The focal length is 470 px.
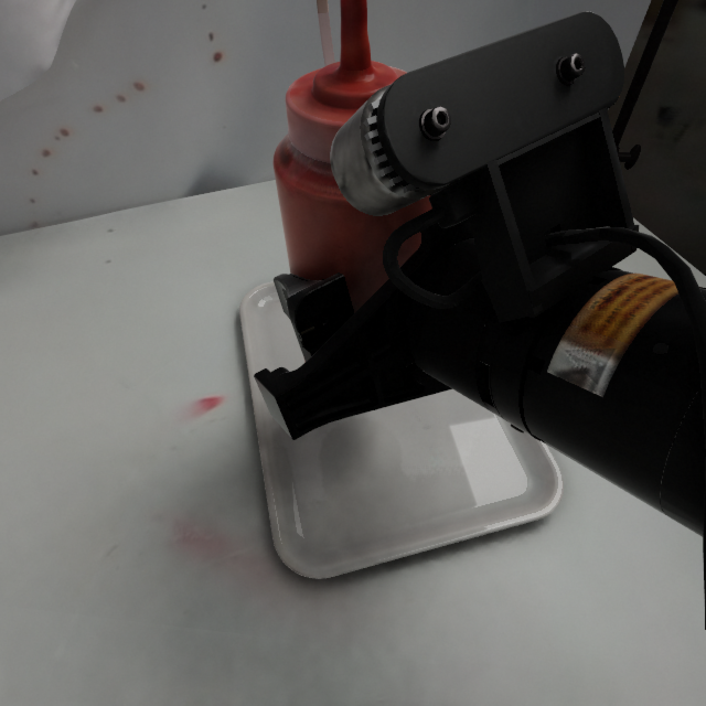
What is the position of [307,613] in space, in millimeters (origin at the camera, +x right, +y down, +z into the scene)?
(-27, 153, 279)

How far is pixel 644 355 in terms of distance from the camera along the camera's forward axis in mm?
109

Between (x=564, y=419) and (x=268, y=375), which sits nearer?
(x=564, y=419)

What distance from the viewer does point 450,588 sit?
0.287 metres

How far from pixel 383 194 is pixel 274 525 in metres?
0.241

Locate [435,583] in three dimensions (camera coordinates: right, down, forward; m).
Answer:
(0.050, 0.140, 0.289)

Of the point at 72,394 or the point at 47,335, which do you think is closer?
the point at 72,394

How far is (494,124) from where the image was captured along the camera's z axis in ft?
0.371

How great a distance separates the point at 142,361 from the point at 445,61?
14.17 inches

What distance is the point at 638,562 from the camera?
0.967ft

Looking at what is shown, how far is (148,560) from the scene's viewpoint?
0.981 feet

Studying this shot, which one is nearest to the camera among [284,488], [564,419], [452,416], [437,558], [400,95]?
[400,95]

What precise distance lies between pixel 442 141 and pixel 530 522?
0.275m

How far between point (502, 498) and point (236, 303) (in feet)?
0.919

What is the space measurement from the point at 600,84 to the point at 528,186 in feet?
0.106

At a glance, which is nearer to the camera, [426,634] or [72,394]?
[426,634]

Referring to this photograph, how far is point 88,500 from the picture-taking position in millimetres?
324

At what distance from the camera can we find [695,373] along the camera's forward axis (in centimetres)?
10.0

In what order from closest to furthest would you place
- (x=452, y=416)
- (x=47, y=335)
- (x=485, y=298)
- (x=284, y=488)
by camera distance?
(x=485, y=298) < (x=284, y=488) < (x=452, y=416) < (x=47, y=335)

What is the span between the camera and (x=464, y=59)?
0.357ft

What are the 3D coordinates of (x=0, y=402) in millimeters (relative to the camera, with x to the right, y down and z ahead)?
(-279, 39, 375)

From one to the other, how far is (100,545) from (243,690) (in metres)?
0.128

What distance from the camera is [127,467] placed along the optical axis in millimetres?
339
